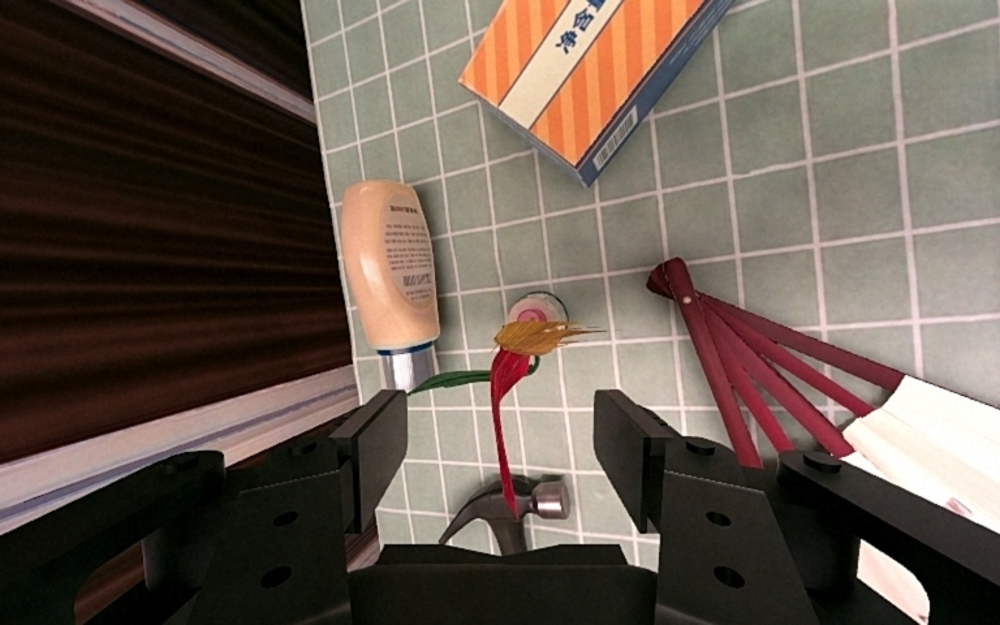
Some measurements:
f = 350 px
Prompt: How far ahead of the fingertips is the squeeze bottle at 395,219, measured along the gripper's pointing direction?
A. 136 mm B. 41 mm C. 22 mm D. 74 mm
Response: A. 136 mm

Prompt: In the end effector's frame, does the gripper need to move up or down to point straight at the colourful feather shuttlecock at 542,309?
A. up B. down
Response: A. up

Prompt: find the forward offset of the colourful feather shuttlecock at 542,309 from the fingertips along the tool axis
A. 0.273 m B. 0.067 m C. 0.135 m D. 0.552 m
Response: C. 0.135 m

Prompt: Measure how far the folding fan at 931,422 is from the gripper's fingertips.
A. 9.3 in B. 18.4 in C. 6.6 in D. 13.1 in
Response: A. 9.3 in

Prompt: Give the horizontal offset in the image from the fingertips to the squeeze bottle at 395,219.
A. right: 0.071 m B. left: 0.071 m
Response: B. left: 0.071 m

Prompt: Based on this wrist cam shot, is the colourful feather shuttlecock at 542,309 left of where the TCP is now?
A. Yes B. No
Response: B. No

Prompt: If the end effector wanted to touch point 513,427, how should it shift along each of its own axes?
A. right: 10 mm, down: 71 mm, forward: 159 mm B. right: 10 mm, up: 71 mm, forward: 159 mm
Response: A. right: 10 mm, down: 71 mm, forward: 159 mm

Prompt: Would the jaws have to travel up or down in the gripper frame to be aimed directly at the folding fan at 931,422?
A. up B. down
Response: B. down

